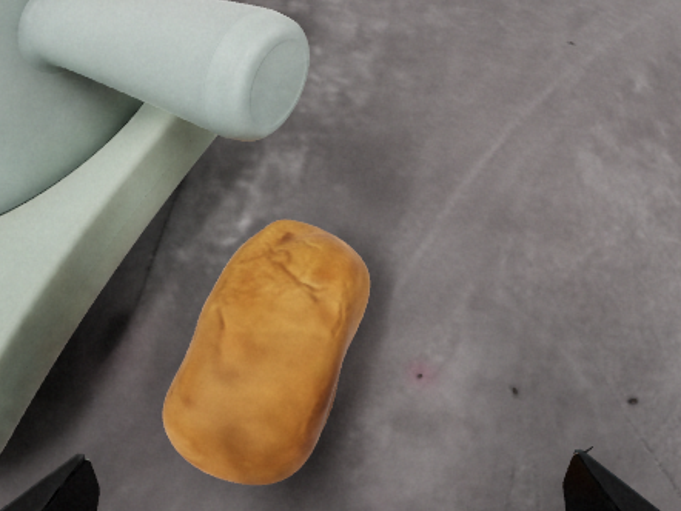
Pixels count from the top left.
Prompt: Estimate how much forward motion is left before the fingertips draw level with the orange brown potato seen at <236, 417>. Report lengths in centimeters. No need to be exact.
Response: About 4 centimeters

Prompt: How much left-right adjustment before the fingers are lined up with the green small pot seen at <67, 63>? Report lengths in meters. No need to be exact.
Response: 0.07 meters left

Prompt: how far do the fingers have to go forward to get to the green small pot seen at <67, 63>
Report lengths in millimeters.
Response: About 73 millimeters

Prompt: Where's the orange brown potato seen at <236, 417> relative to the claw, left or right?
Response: Left

